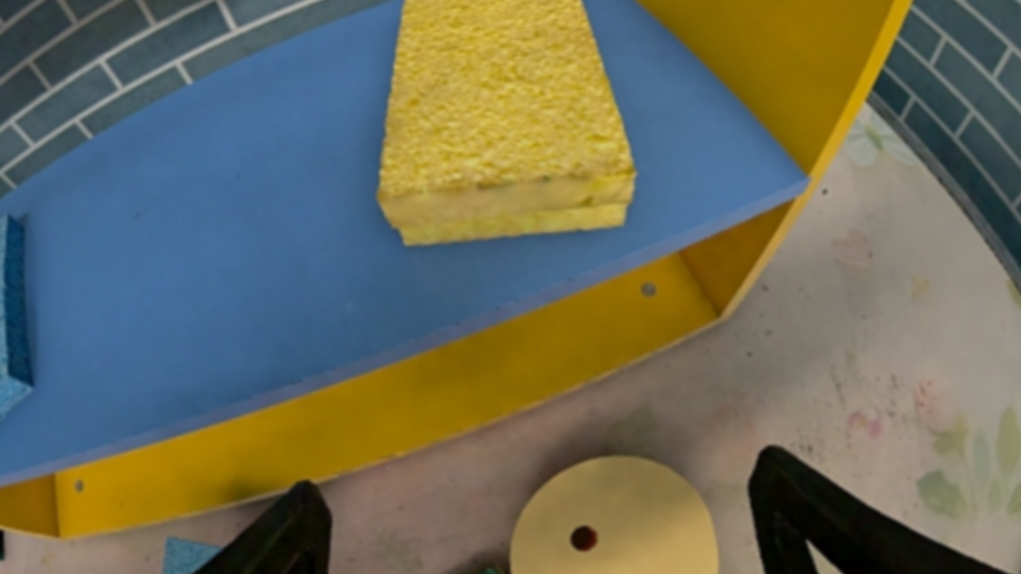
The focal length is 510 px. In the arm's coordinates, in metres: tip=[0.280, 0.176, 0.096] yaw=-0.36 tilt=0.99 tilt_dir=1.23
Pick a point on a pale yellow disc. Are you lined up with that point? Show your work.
Pale yellow disc: pixel (632, 551)
Going straight down, the gripper lands at: (545, 513)
Gap right in the picture: about 0.040 m
Gap up in the picture: about -0.023 m
Picture right, in the arm's axes = (cos(yaw), sin(yaw)) = (cos(-0.36), sin(-0.36)) = (0.936, -0.352)
Picture up, in the arm's axes = (-sin(yaw), cos(yaw)) = (0.352, 0.936)
Move = gap right * picture right + gap up * picture up = 0.040 * (0.936, -0.352) + (-0.023) * (0.352, 0.936) = (0.029, -0.036) m
Target = tip + move = (0.280, 0.176) + (0.029, -0.036) = (0.309, 0.140) m
Length of the move = sqrt(0.029^2 + (-0.036)^2) = 0.046 m
Lined up (within 0.02 m)? 0.046 >= 0.02, so no
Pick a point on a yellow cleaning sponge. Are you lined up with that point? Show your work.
Yellow cleaning sponge: pixel (513, 48)
Going straight down, the gripper lands at: (545, 513)
Gap right in the picture: about 0.004 m
Gap up in the picture: about 0.149 m
Picture right, in the arm's axes = (cos(yaw), sin(yaw)) = (cos(-0.36), sin(-0.36)) = (0.936, -0.352)
Picture up, in the arm's axes = (-sin(yaw), cos(yaw)) = (0.352, 0.936)
Move = gap right * picture right + gap up * picture up = 0.004 * (0.936, -0.352) + 0.149 * (0.352, 0.936) = (0.056, 0.138) m
Target = tip + move = (0.280, 0.176) + (0.056, 0.138) = (0.336, 0.314) m
Length of the move = sqrt(0.056^2 + 0.138^2) = 0.149 m
Lined up (within 0.02 m)? 0.149 >= 0.02, so no
